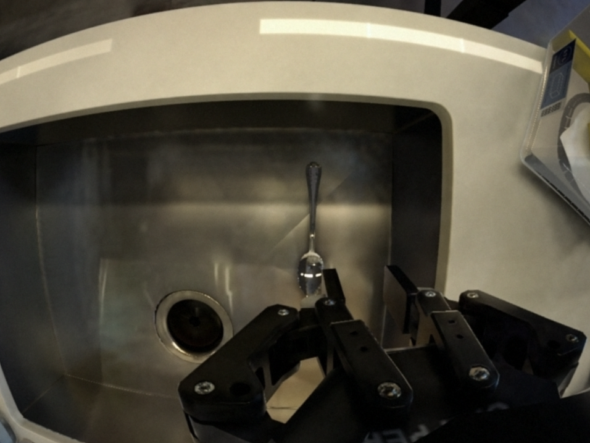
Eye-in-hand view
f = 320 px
- What's the as-the-crow-flies distance from the spot at pixel (x=517, y=154) to the metal spoon at (x=306, y=281) (cm)? A rough figure will do. Leave out the unit.
= 29
- The spot at pixel (x=517, y=154) — depth (cm)? A rough figure will do. Leave out the unit.
= 23
- Which is the far one, the spot at pixel (x=377, y=107) or the metal spoon at (x=306, y=281)?
= metal spoon at (x=306, y=281)
- how far is it the spot at pixel (x=172, y=126) to the spot at pixel (x=320, y=104)
Give it in cm. A rough figure will do. Leave out the unit.
= 20
- What depth would a depth sensor at the camera report for the spot at pixel (x=458, y=129) (cm)? A rough figure will do. Leave out the unit.
= 23
